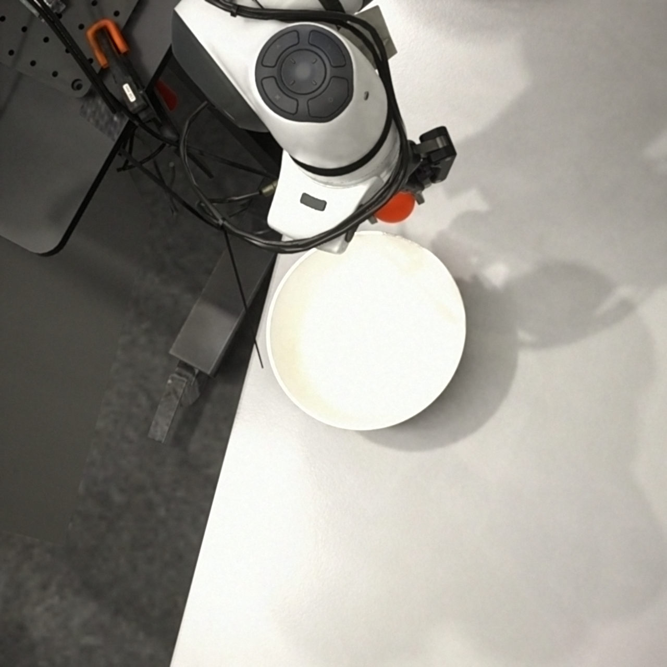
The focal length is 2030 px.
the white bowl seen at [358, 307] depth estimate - 1.8 metres
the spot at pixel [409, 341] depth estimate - 1.8 metres
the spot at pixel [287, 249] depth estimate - 1.5 metres
